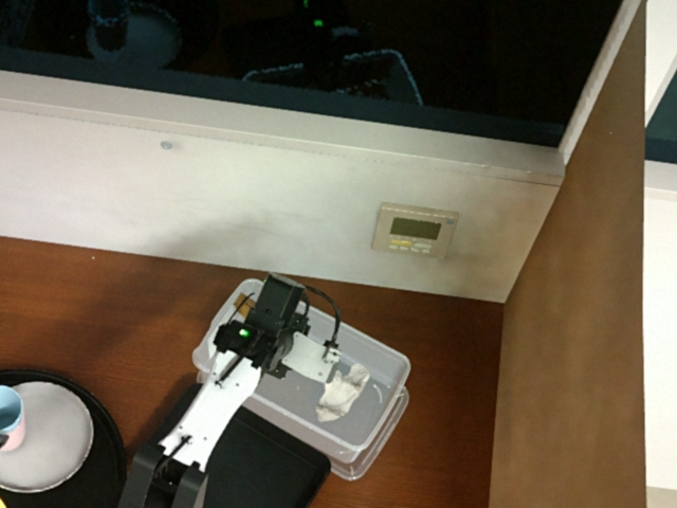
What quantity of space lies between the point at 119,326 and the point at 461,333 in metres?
0.59

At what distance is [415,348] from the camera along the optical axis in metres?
1.98

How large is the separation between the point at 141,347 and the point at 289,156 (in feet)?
1.44

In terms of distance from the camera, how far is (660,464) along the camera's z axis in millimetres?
2583

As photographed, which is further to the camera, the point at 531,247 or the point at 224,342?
the point at 531,247

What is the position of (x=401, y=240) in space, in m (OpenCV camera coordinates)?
(0.104, -0.022, 1.887)

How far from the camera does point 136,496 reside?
1.41 m

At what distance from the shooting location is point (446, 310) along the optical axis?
2029 mm

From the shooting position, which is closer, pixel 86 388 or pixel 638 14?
pixel 638 14

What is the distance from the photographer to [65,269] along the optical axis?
1992 millimetres

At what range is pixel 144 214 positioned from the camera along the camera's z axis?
1916 millimetres

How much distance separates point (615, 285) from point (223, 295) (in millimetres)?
870

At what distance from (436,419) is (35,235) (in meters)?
0.76

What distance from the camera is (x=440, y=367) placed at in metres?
1.97

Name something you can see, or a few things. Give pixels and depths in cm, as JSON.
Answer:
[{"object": "white crumpled tissue", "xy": [334, 406], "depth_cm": 187.0}]

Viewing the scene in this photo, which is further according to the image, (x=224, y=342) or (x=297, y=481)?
(x=297, y=481)

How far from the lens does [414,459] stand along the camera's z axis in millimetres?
1872

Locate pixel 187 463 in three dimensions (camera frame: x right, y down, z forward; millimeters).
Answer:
(-184, 255, 1397)
